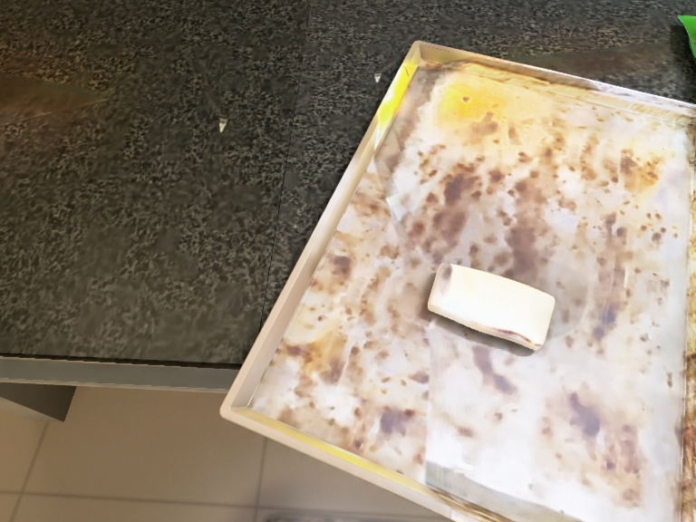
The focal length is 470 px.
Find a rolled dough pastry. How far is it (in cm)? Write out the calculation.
Pixel: (517, 303)
Endpoints: (433, 284), (548, 323)
Apparent size = √((548 − 433)² + (323 − 284)²) = 121 px
Real size ≈ 12.6 cm
Depth = focal length × real size / apparent size = 470 × 12.6 / 121 = 48.9 cm
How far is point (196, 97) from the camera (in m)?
0.72
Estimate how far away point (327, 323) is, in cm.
52.1
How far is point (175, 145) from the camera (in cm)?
66.7
